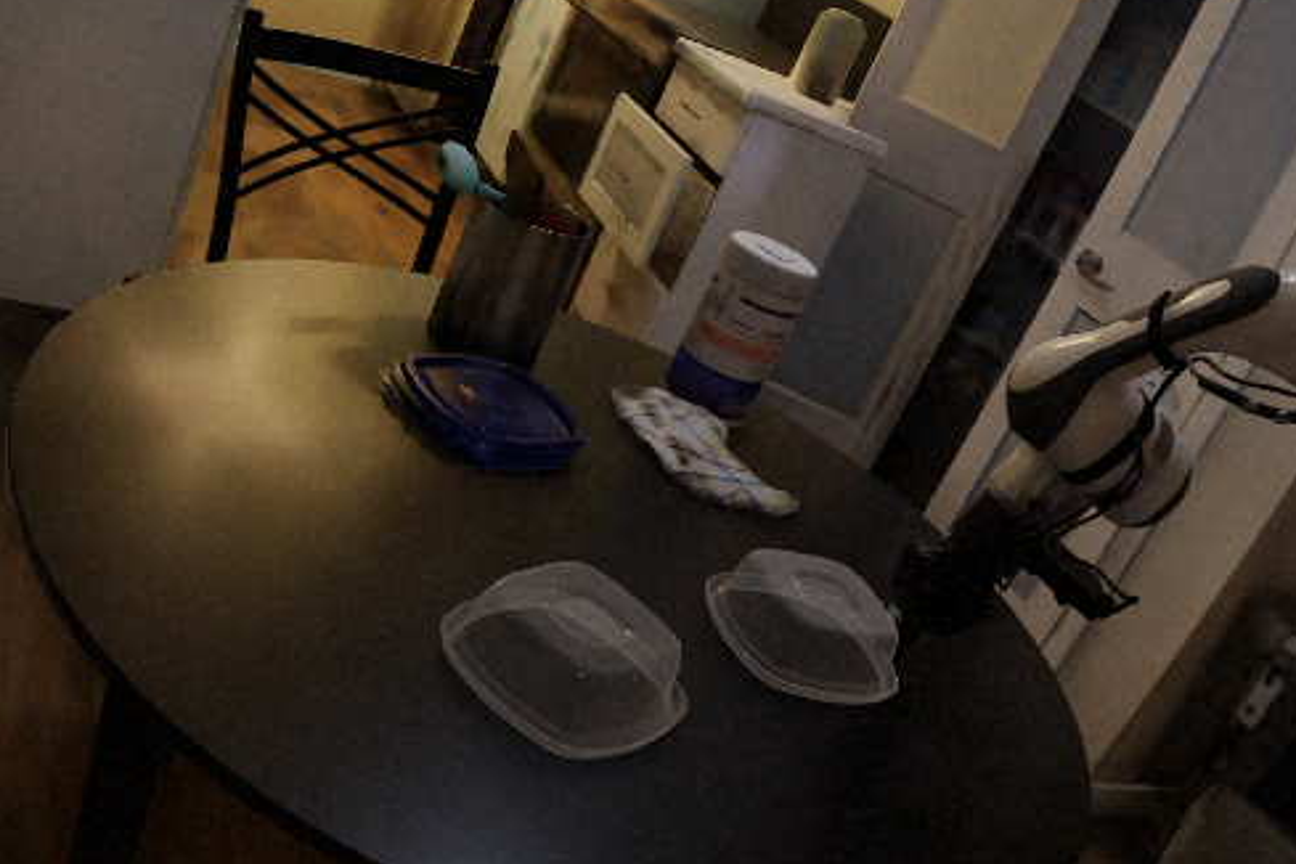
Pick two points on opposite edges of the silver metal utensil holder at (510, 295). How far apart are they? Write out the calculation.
Physical size: about 12.4 cm
Opposite edges: (453, 258), (561, 300)
Size in pixels = sqrt((561 - 453)^2 + (300 - 258)^2) = 116 px
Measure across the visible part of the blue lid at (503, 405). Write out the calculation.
Physical size: about 18.2 cm
Opposite edges: (403, 380), (579, 424)
Size in pixels = sqrt((579 - 403)^2 + (424 - 380)^2) = 181 px
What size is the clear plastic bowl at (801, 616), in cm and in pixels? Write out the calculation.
Physical size: about 16.8 cm
Opposite edges: (710, 610), (898, 641)
Size in pixels = sqrt((898 - 710)^2 + (641 - 610)^2) = 191 px
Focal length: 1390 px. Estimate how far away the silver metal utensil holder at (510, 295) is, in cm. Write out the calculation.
Depth = focal length * physical size / size in pixels = 1390 * 12.4 / 116 = 148.6 cm
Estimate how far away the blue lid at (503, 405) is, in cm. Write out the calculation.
Depth = focal length * physical size / size in pixels = 1390 * 18.2 / 181 = 139.8 cm
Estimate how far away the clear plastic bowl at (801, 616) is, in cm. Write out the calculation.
Depth = focal length * physical size / size in pixels = 1390 * 16.8 / 191 = 122.3 cm
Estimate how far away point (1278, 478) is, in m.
2.385
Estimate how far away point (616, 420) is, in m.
1.500
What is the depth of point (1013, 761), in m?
1.217
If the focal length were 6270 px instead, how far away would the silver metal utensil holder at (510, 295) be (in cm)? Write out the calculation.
Depth = focal length * physical size / size in pixels = 6270 * 12.4 / 116 = 670.2 cm
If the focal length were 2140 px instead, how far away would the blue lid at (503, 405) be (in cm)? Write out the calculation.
Depth = focal length * physical size / size in pixels = 2140 * 18.2 / 181 = 215.2 cm
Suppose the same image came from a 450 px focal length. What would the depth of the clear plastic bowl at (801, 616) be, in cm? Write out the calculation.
Depth = focal length * physical size / size in pixels = 450 * 16.8 / 191 = 39.6 cm
